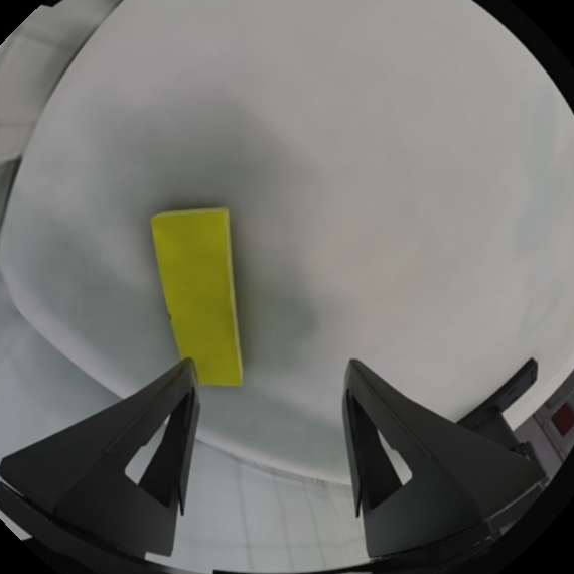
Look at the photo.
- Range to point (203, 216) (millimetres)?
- 90 millimeters
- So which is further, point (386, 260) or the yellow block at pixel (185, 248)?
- point (386, 260)
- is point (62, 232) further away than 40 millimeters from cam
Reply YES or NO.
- YES
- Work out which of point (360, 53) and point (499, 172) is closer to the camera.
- point (360, 53)
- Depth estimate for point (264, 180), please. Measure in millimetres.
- 97 millimeters
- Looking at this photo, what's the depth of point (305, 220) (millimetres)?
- 106 millimeters
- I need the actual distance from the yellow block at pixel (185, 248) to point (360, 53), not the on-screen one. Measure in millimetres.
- 114 millimeters
